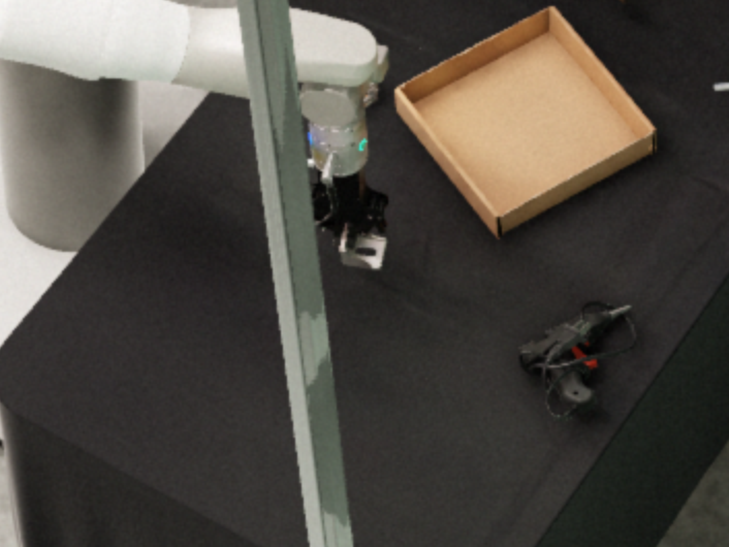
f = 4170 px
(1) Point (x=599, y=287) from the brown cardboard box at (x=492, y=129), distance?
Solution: ~0.8 feet.
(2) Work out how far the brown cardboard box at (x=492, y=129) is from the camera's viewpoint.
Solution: ~14.6 feet.
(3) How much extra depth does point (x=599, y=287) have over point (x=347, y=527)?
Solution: ~5.3 feet.
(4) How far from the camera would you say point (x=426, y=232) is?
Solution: ~14.3 feet.
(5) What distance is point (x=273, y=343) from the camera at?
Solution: ~14.1 feet.
